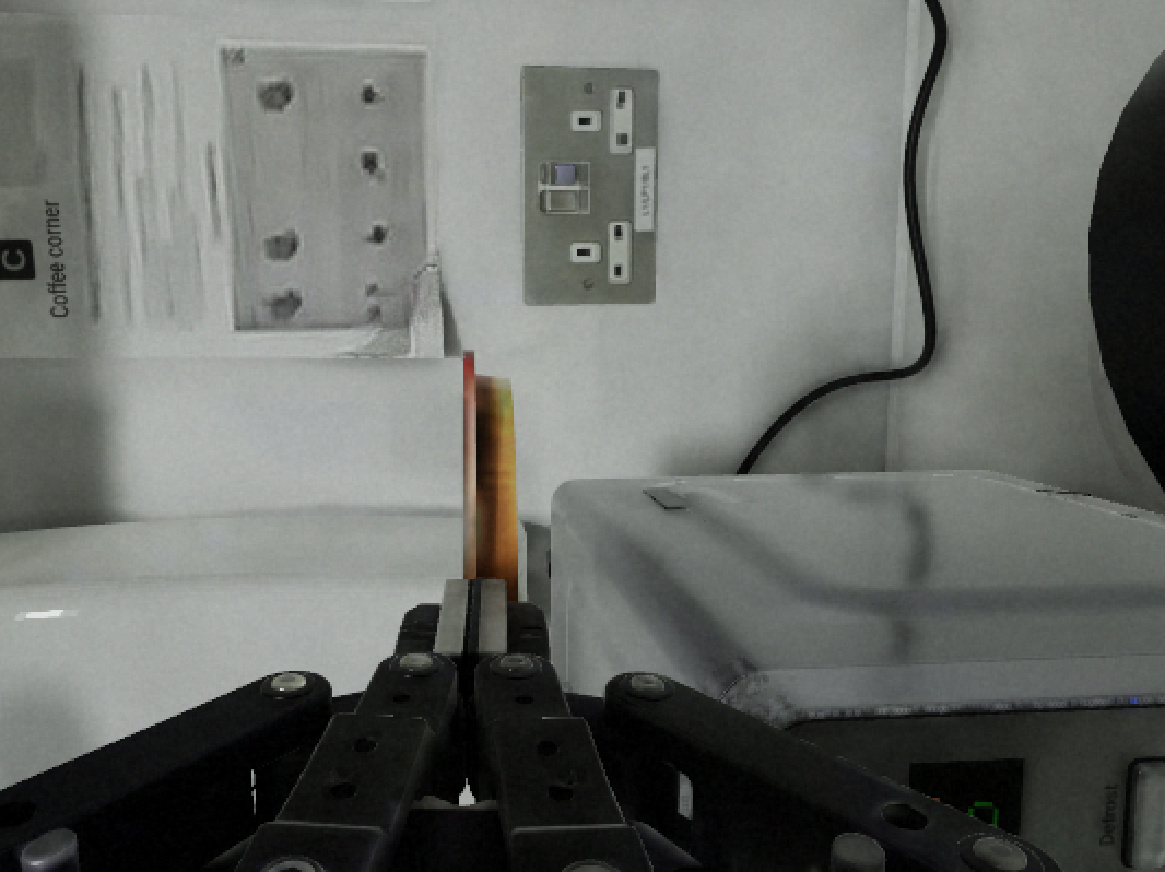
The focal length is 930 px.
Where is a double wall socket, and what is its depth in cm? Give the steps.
Location: (591, 121)
Edges: (590, 67), (590, 303)
Span in the image = 303 − 67 = 236 px
Actual span ≈ 14.4 cm
Depth = focal length × actual span / span in the image = 930 × 14.4 / 236 = 56.7 cm
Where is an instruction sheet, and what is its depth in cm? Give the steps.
Location: (136, 215)
Edges: (167, 15), (167, 355)
Span in the image = 355 − 15 = 340 px
Actual span ≈ 20.2 cm
Depth = focal length × actual span / span in the image = 930 × 20.2 / 340 = 55.3 cm
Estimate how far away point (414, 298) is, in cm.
57.9
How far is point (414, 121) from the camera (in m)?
0.571
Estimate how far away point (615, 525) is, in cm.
35.6
